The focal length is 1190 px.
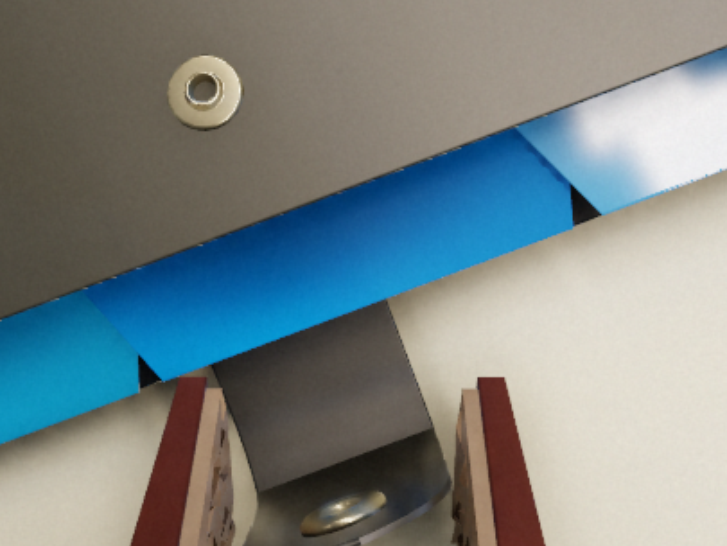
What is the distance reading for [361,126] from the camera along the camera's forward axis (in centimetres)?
16.0

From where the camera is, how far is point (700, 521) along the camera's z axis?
0.554ft

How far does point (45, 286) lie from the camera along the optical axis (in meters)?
0.160

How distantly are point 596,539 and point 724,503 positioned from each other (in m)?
0.019

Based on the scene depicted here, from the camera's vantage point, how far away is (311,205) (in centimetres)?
16.6

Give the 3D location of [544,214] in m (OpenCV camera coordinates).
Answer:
(0.025, -0.008, 0.163)

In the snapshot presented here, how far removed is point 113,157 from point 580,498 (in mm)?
81

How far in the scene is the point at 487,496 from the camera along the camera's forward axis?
13.5 centimetres

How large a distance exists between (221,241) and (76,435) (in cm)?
3.6

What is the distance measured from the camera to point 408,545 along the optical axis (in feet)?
0.558

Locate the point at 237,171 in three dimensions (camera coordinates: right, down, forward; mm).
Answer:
(-17, -14, 160)

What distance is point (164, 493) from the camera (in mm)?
135

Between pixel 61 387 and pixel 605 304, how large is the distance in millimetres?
78

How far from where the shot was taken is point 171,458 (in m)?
0.139

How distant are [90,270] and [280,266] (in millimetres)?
26

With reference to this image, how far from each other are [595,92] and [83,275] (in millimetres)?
73

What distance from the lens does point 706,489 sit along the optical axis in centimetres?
16.9

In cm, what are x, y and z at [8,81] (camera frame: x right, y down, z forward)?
(-4.9, -2.6, 16.4)
